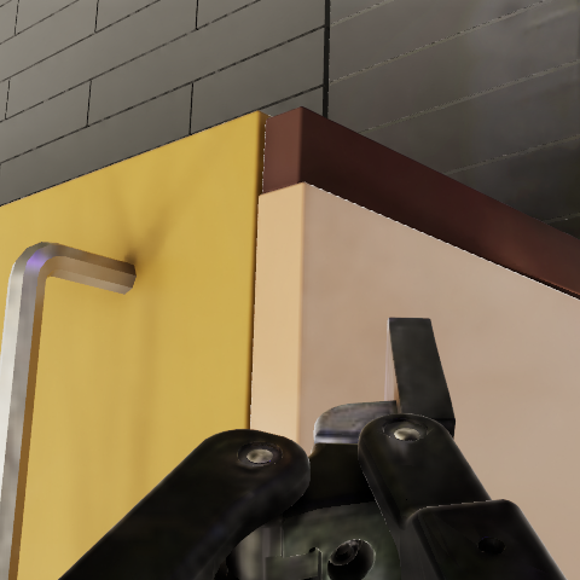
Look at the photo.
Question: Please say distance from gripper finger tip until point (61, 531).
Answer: 17.5 centimeters

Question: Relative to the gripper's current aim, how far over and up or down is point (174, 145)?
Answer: 8.2 centimeters to the left; 0.9 centimeters up

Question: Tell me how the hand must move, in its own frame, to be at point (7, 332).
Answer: 12.1 centimeters to the left; 3.0 centimeters down; 8.5 centimeters forward

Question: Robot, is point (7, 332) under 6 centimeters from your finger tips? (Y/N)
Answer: N

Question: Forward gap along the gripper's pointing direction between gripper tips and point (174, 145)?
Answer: 13.5 centimeters

